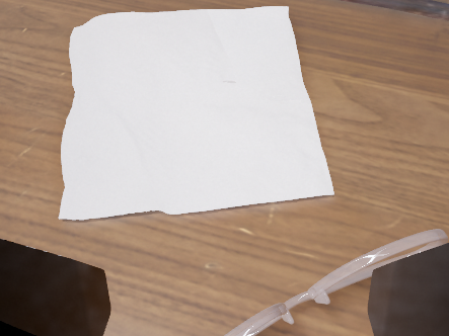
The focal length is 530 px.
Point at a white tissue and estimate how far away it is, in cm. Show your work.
Position in the image: (193, 90)
Edge pixels: (66, 117), (312, 104)
Apparent size = √((312 − 66)² + (117 − 104)²) = 246 px
True size ≈ 13.9 cm
Depth = focal length × true size ÷ apparent size = 530 × 13.9 ÷ 246 = 29.9 cm
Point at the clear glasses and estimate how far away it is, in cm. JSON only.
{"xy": [439, 236], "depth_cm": 20.5}
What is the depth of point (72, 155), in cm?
28.9
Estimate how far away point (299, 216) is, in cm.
26.5
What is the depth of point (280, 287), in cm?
24.5
